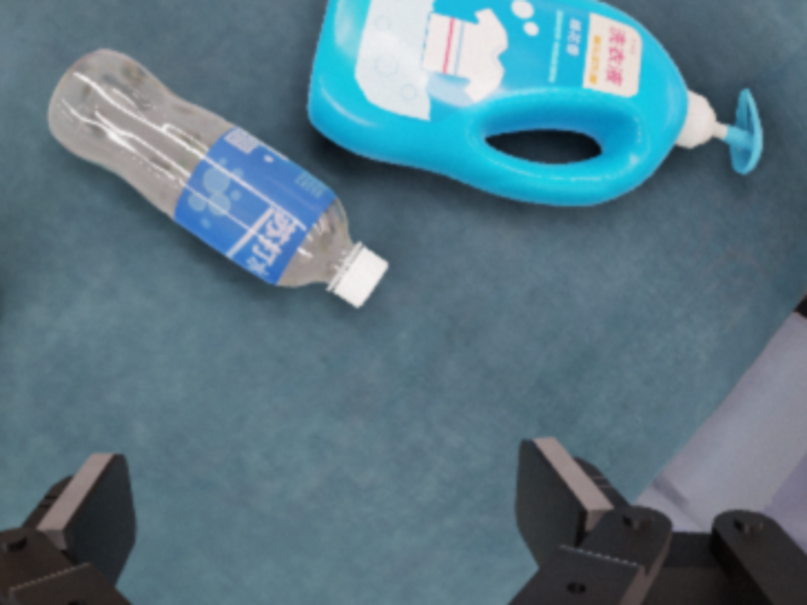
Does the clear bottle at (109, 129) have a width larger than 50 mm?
yes

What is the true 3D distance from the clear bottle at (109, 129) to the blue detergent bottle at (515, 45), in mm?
approximately 226 mm

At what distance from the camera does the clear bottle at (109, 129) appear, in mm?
approximately 349 mm

